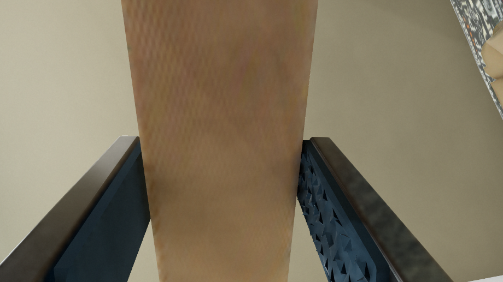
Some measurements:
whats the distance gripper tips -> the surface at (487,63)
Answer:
14.4 in away.
